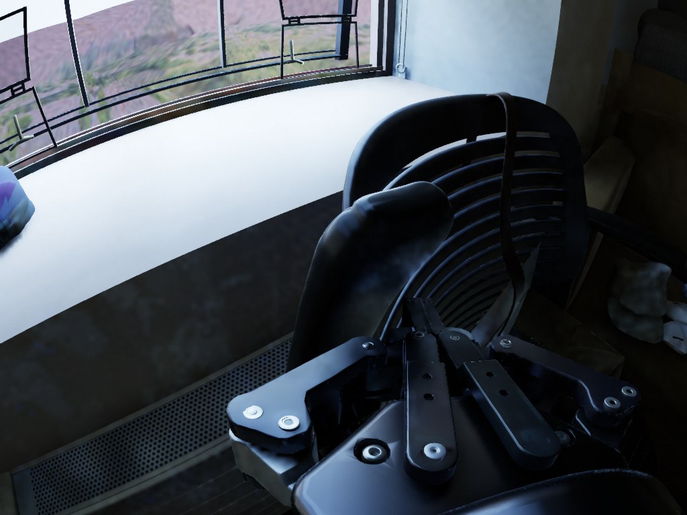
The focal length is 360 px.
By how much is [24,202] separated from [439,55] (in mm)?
937

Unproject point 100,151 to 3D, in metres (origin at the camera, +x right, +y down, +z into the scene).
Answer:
(-0.460, -0.202, 0.548)

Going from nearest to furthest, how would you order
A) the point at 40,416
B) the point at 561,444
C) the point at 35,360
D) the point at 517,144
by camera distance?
the point at 561,444
the point at 35,360
the point at 40,416
the point at 517,144

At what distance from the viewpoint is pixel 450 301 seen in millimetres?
468

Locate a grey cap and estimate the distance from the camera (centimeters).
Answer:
[637, 283], 61.5 centimeters

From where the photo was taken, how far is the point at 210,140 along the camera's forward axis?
0.540 m

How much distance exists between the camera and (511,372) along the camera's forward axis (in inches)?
4.47

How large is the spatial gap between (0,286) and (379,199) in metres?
0.431

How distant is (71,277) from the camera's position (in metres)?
0.285

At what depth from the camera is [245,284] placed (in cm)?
38.4

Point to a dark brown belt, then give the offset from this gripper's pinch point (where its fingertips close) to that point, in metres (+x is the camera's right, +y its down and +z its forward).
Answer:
(513, 263), offset (0.180, -0.021, 0.248)

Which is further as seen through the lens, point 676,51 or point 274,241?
point 676,51

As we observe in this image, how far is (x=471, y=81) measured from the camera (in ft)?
2.496

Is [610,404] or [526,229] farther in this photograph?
[526,229]

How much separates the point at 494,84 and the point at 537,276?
470 mm

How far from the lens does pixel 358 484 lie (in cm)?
6.4

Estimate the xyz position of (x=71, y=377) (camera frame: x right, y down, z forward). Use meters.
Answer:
(-0.286, 0.127, 0.284)

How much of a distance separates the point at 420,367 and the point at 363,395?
3.0cm

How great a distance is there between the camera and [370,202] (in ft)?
0.352
